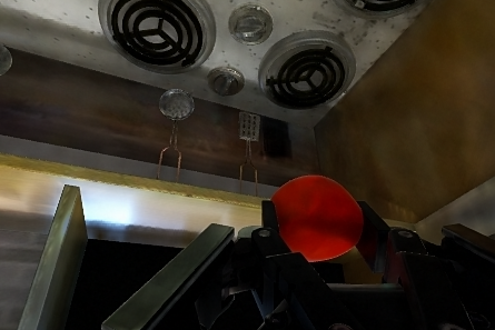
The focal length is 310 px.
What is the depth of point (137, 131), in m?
0.409
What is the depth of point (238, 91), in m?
0.456
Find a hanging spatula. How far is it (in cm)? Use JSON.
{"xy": [240, 135], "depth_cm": 39.9}
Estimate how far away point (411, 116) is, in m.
0.343
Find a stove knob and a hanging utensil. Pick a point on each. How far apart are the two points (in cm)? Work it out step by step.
Stove knob: at (248, 26), depth ≈ 35.7 cm
Hanging utensil: at (174, 98), depth ≈ 38.3 cm
Difference across the image ≈ 12.2 cm
Depth difference = 38.3 - 35.7 = 2.6 cm
Total distance = √(difference across the image² + depth difference²) = √(12.2² + 2.6²) = 12.5 cm
